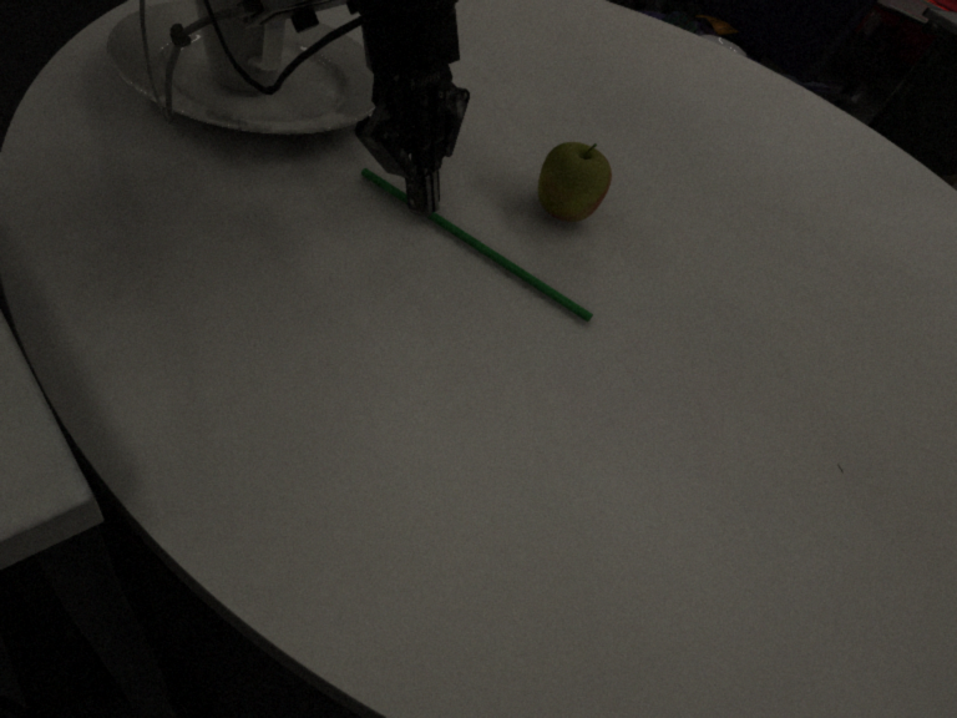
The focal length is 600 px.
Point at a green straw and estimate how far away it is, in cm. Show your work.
Position in the image: (587, 314)
Edge pixels: (431, 215), (590, 318)
Apparent size = √((590 − 431)² + (318 − 215)²) = 189 px
Actual size ≈ 16.9 cm
Depth = focal length × actual size / apparent size = 600 × 16.9 / 189 = 53.7 cm
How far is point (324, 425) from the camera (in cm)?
38.3
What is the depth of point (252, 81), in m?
0.423
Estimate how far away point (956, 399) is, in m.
0.574
